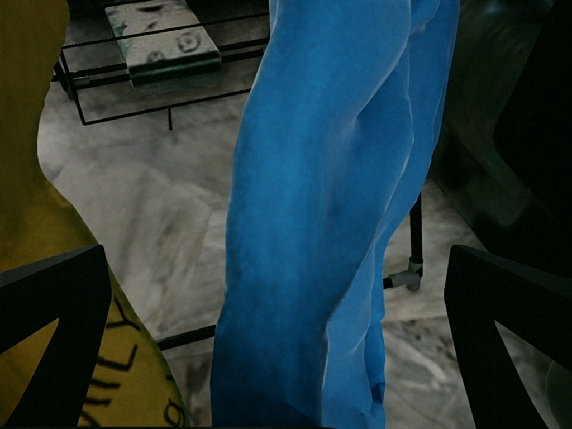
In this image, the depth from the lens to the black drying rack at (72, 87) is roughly 117.5 cm.
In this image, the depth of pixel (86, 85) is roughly 139.5 cm.
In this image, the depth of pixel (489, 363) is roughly 10.6 cm.
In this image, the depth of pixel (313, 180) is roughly 10.1 cm.
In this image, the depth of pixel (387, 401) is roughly 84.4 cm.
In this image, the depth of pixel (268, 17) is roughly 172.6 cm.
